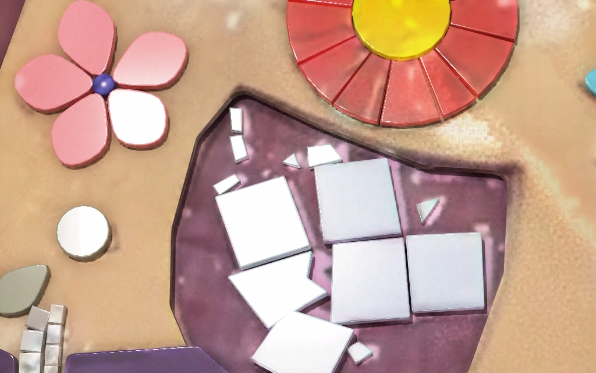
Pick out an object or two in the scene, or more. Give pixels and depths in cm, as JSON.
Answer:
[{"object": "white tile", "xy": [298, 341], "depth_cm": 43.6}]

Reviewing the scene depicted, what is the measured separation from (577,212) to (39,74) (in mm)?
144

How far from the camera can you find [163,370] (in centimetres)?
43.5

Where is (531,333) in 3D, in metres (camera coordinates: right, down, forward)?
(0.057, 0.036, 0.431)

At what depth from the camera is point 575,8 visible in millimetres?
452

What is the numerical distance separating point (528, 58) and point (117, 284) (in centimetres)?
12.0

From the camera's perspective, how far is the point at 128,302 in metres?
0.443

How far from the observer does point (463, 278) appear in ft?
1.432

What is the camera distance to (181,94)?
17.98 inches

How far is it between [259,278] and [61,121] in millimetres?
67

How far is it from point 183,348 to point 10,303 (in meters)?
0.046

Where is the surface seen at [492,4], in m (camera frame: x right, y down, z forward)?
(0.050, -0.047, 0.452)

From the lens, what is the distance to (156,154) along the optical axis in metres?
0.453

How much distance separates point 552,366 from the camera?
1.406 feet

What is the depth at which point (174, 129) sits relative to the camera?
45.4 centimetres
